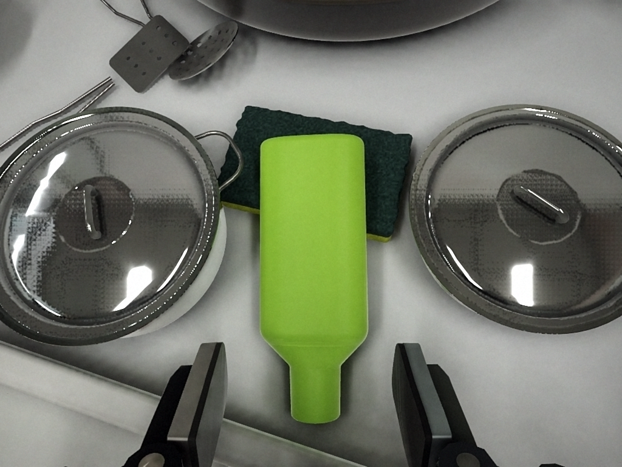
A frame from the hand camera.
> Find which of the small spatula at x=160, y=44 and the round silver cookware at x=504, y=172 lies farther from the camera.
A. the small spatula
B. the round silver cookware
A.
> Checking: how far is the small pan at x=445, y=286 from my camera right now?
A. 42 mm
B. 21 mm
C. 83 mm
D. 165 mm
D.
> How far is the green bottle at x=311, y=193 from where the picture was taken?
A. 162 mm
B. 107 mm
A.
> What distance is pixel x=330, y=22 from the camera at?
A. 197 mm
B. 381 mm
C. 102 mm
A.
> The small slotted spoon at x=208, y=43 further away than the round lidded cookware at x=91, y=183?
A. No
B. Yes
B.
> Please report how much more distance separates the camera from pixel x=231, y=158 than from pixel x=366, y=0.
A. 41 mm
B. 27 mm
B.
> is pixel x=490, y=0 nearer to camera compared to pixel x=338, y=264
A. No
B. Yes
A.
